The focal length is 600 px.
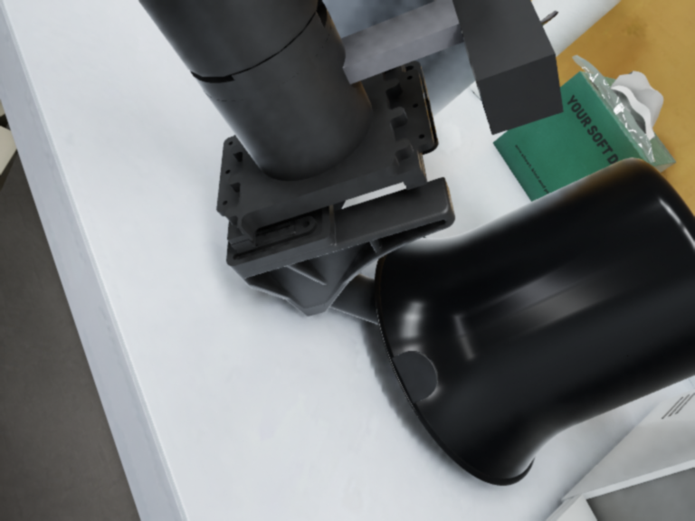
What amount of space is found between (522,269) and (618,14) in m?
0.51

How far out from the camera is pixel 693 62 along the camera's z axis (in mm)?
640

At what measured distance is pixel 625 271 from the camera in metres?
0.30

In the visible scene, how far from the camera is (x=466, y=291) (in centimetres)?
33.5

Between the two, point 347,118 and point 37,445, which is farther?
point 37,445

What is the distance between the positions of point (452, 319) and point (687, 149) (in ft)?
1.55

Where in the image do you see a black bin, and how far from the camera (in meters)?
(575,265), 0.314 meters

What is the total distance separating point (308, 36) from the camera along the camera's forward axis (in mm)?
209

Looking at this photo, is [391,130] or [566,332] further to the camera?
[566,332]

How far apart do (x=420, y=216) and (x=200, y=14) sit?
112mm

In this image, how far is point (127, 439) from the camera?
273 millimetres

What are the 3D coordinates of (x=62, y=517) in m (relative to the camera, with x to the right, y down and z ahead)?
(-0.462, 0.418, 0.969)

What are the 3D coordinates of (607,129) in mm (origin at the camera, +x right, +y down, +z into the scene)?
(252, -127, 578)

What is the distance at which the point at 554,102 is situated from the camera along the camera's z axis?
20.3 cm

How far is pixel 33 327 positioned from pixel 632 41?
106.0 centimetres

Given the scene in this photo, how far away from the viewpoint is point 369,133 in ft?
0.82

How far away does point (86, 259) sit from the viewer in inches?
11.18

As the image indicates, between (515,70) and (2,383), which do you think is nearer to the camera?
(515,70)
